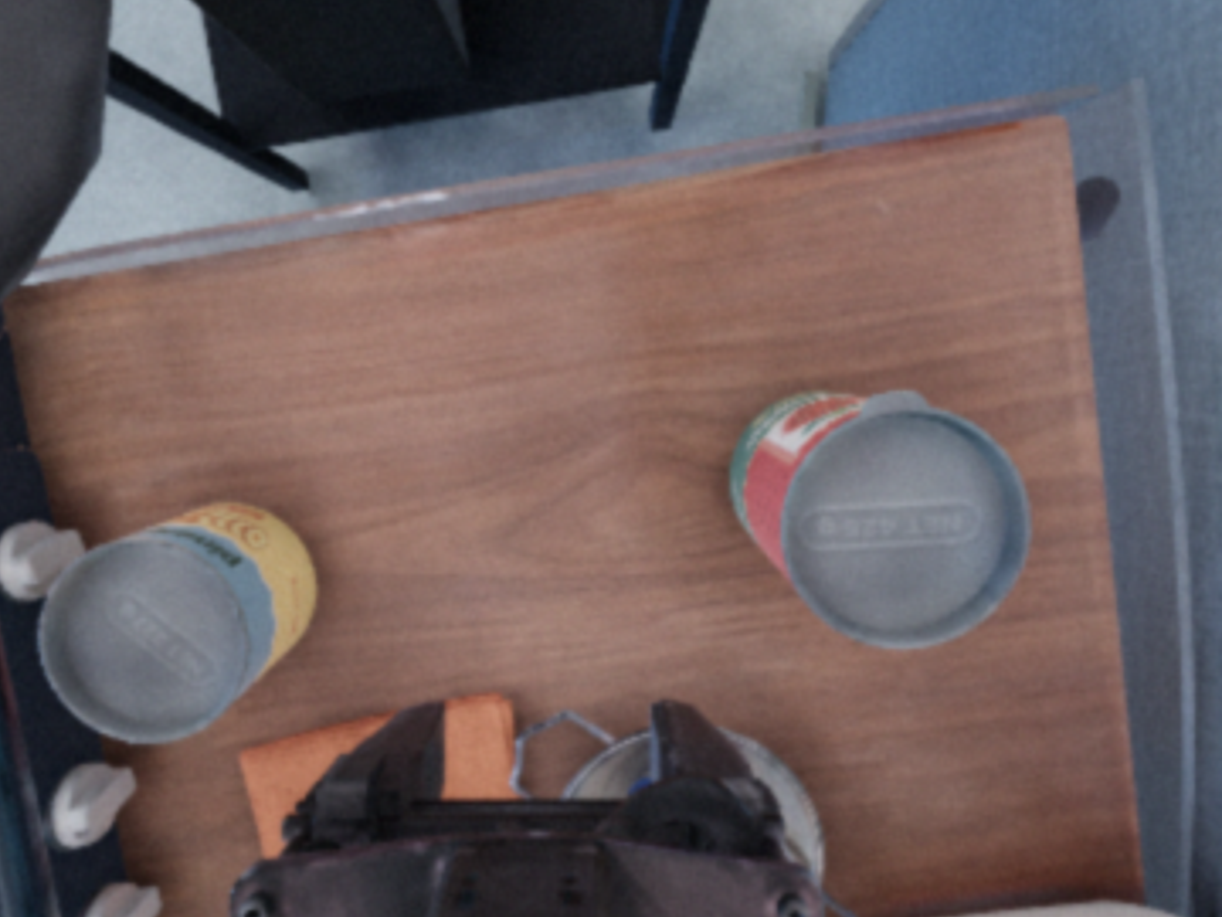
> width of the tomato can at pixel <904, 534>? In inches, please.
roughly 2.5 inches
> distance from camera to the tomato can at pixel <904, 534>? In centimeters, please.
roughly 20.1 centimeters
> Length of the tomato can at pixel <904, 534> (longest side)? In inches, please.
roughly 3.5 inches
